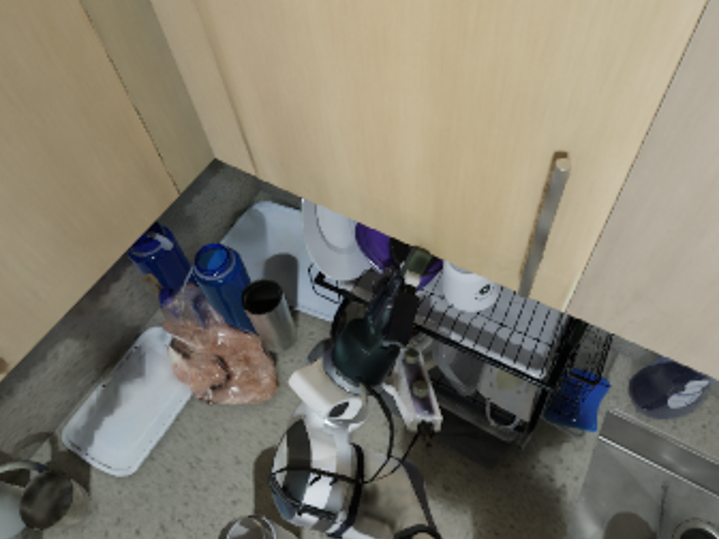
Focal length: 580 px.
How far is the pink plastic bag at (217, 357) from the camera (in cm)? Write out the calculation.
Physical span ≈ 27.6 cm
Edge pixels: (162, 302), (261, 401)
Span in the image = √((261 - 162)² + (401 - 302)²) = 140 px
Depth = focal length · physical span / span in the image = 580 · 27.6 / 140 = 114.3 cm
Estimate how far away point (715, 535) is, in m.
1.14
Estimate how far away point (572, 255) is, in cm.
55.1
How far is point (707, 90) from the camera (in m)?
0.36
